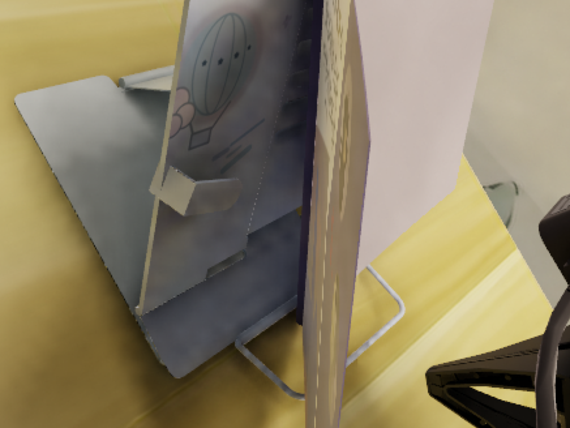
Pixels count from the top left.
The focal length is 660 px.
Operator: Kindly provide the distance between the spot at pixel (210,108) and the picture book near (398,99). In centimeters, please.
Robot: ~13.6cm
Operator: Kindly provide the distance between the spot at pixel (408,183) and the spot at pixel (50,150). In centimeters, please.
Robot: ~22.1cm
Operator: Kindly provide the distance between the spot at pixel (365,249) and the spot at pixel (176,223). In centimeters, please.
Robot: ~15.4cm
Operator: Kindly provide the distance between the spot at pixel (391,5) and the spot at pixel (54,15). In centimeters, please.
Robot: ~18.2cm
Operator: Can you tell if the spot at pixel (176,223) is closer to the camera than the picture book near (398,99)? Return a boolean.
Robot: True
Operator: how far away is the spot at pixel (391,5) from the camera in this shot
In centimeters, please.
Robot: ~32.1cm
